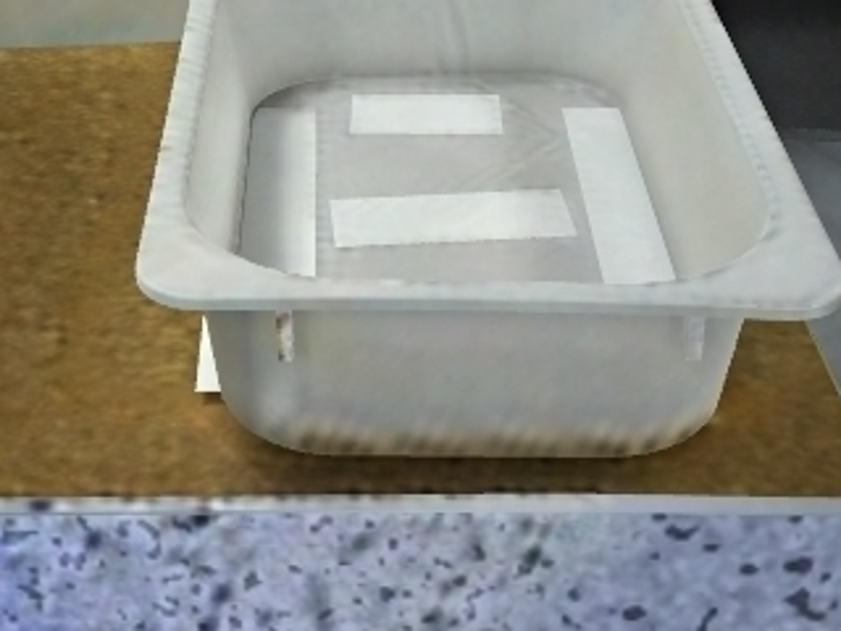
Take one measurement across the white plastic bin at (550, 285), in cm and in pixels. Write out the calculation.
Physical size: about 29.6 cm
Edges: (147, 204), (804, 186)
Size in pixels = sqrt((804 - 147)^2 + (204 - 186)^2) = 657 px
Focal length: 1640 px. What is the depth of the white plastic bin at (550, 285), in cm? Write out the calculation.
Distance = focal length * physical size / size in pixels = 1640 * 29.6 / 657 = 73.9 cm
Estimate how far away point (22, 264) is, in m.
0.902
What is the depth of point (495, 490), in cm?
71.5
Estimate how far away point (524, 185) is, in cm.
93.3
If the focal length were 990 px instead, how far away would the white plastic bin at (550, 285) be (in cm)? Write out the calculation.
Distance = focal length * physical size / size in pixels = 990 * 29.6 / 657 = 44.6 cm
